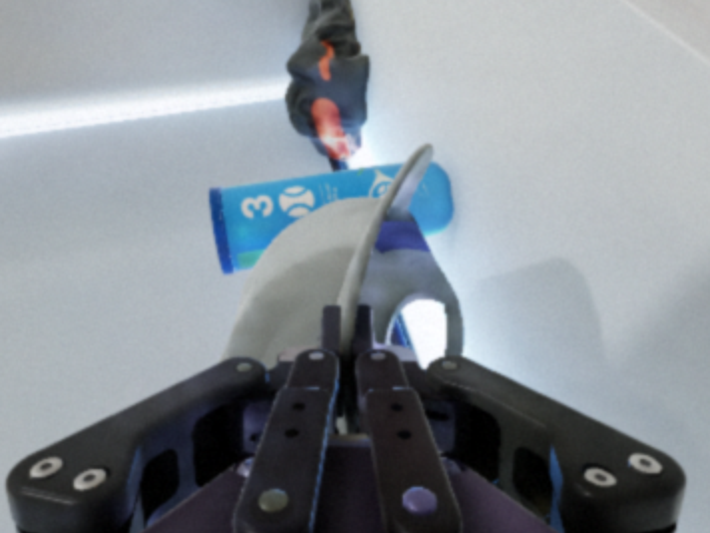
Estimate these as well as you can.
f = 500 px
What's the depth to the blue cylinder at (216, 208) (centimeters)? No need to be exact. I'd say 40 centimeters.
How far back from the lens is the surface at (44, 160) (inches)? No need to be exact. Its depth is about 31 inches.
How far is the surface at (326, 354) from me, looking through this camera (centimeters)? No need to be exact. Roughly 14 centimeters from the viewpoint.
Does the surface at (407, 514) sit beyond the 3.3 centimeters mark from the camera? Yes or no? Yes.
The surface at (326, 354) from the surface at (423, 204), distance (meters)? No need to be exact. Approximately 0.31 meters.
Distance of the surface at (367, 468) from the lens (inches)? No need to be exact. Roughly 4 inches from the viewpoint.
